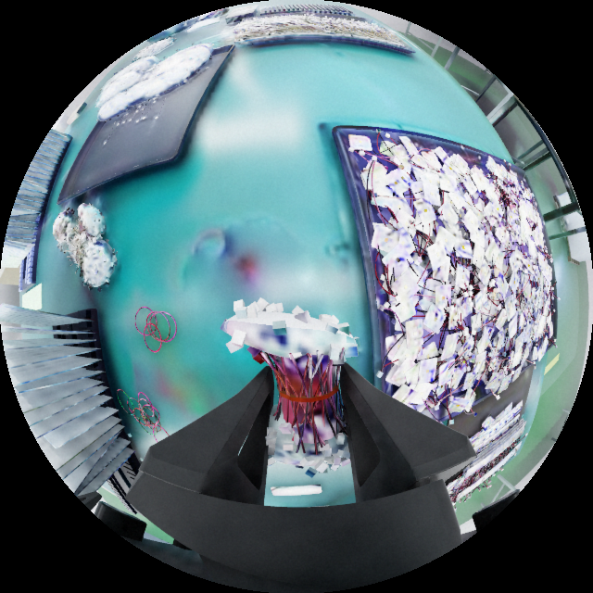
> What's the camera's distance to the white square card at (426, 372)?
Close to 151 mm.
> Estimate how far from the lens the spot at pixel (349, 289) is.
Looks like 172 mm.
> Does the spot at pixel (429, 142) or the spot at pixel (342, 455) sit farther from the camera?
The spot at pixel (429, 142) sits farther back.
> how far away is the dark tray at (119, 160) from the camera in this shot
I'd estimate 181 mm.
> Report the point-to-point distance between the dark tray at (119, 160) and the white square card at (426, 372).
That's roughly 480 mm.
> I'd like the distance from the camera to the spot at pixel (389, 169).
The spot at pixel (389, 169) sits about 169 mm away.
